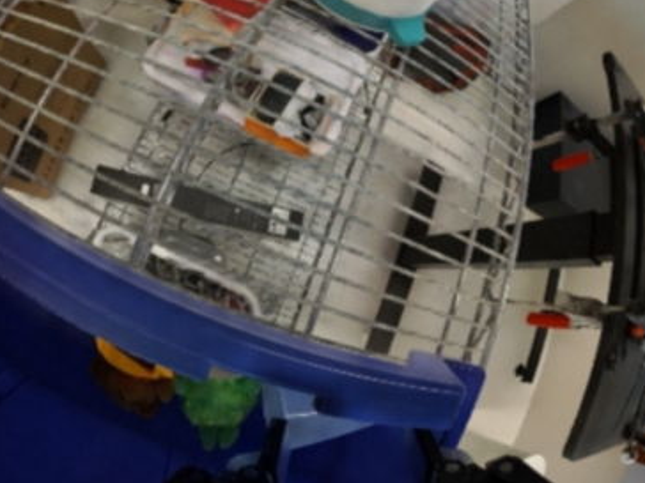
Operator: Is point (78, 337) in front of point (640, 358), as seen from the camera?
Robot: Yes
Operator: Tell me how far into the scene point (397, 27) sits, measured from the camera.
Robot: ~8.0 in
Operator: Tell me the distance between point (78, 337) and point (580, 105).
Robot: ~69.6 in
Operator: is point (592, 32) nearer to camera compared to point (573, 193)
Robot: Yes
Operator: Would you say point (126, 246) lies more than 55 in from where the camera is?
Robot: No
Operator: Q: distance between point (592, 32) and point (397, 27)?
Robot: ~47.7 in
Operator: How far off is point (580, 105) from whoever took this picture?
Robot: ~43.0 in
